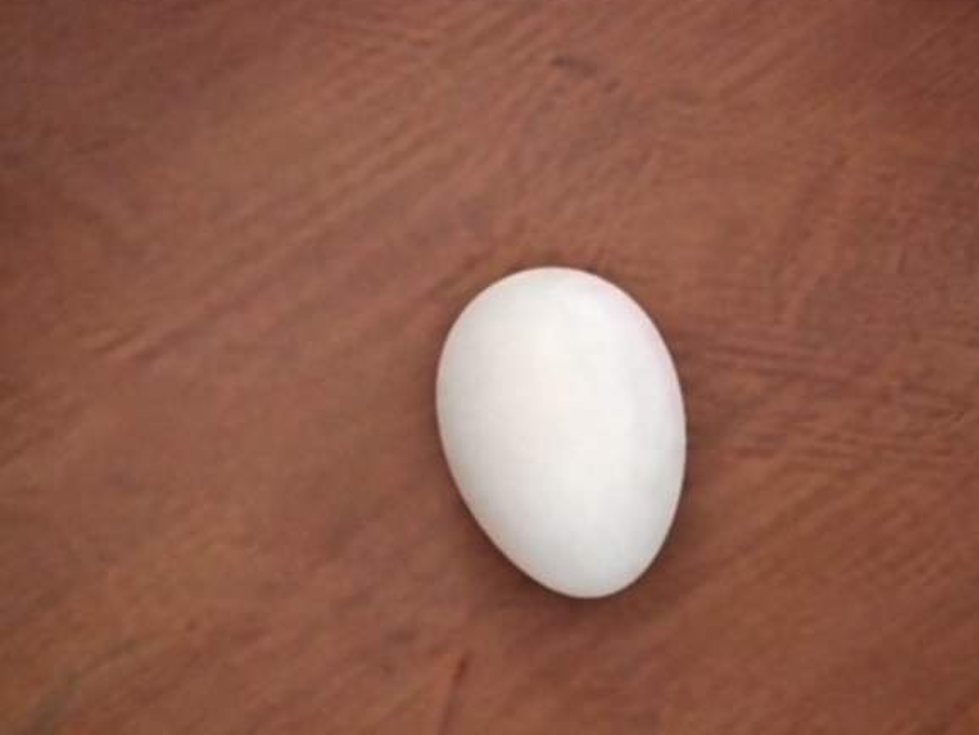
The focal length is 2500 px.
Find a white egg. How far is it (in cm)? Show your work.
Pixel: (553, 481)
Opposite edges: (560, 268), (560, 591)
Span in pixels = 591 - 268 = 323 px
Actual span ≈ 5.5 cm
Depth = focal length · actual span / span in pixels = 2500 · 5.5 / 323 = 42.6 cm
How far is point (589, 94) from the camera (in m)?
0.489
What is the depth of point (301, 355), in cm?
46.3
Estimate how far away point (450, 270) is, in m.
0.471
